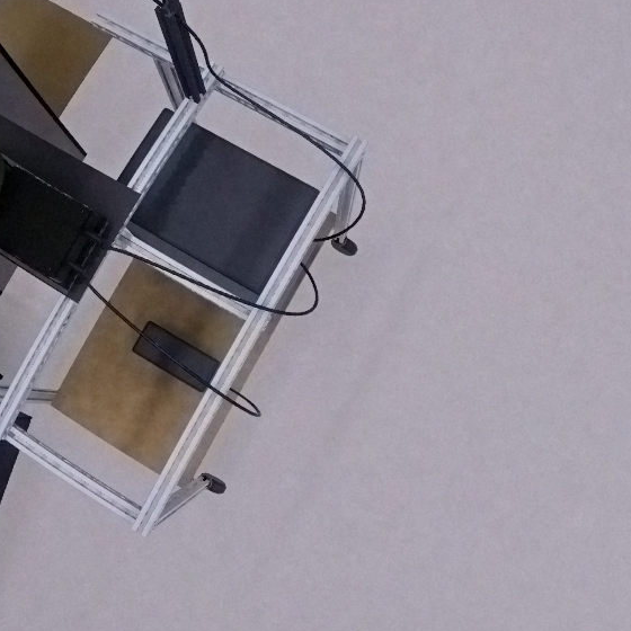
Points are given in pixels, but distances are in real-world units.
The Euclidean distance from the spot at (x=98, y=239) to the spot at (x=252, y=180) measures 0.239 m.
The Euclidean distance from the spot at (x=277, y=318) to the spot at (x=54, y=171) measures 0.487 m.
The Euclidean distance from the spot at (x=135, y=399) to the spot at (x=122, y=291) measures 0.187 m.
